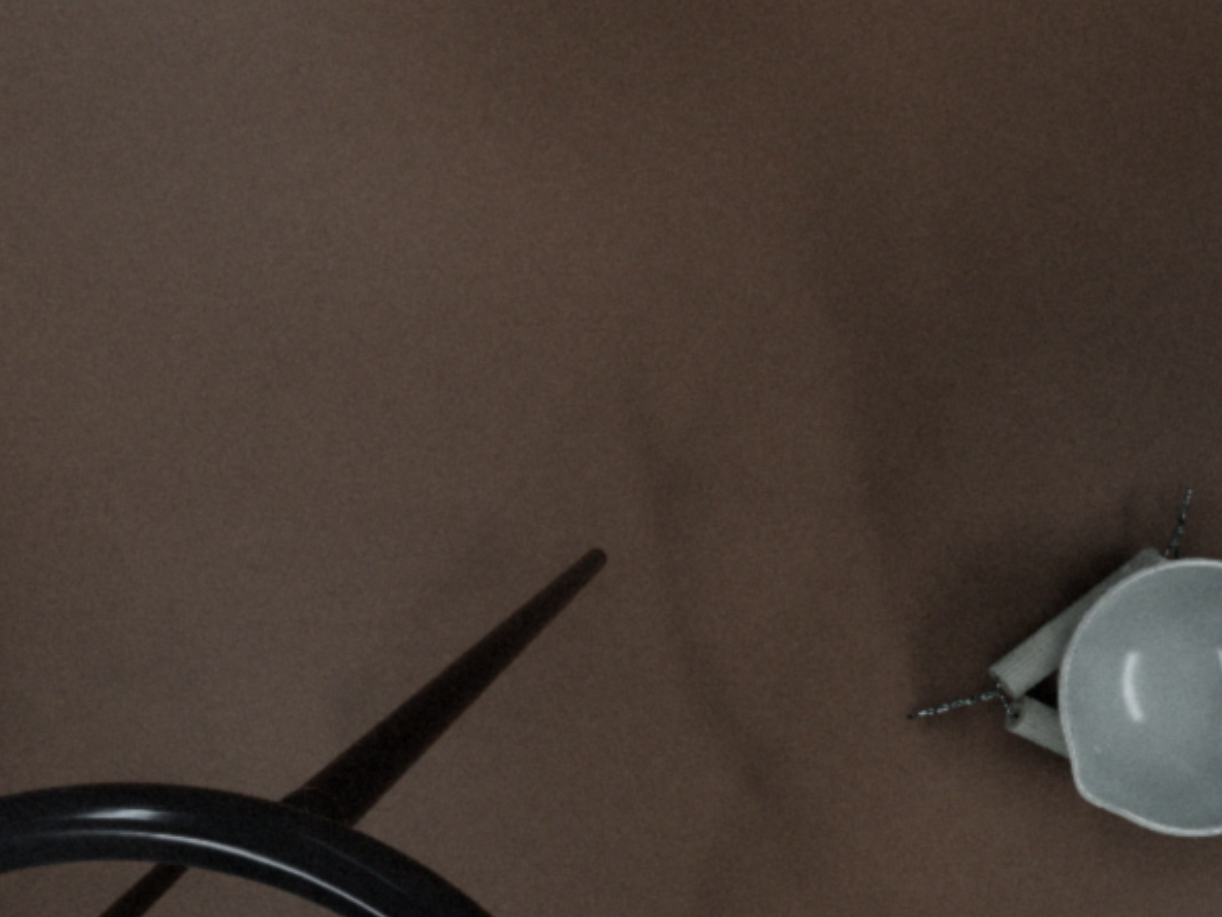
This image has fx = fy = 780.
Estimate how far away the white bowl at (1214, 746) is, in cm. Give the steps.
Real size ≈ 6.7 cm
Edges: (1196, 558), (1196, 835)
Apparent size = 835 - 558 = 277 px
Distance from the camera = focal length · real size / apparent size = 780 · 6.7 / 277 = 18.9 cm
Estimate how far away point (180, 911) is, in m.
0.21
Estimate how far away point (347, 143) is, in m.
0.21
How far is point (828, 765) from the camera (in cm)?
21.7
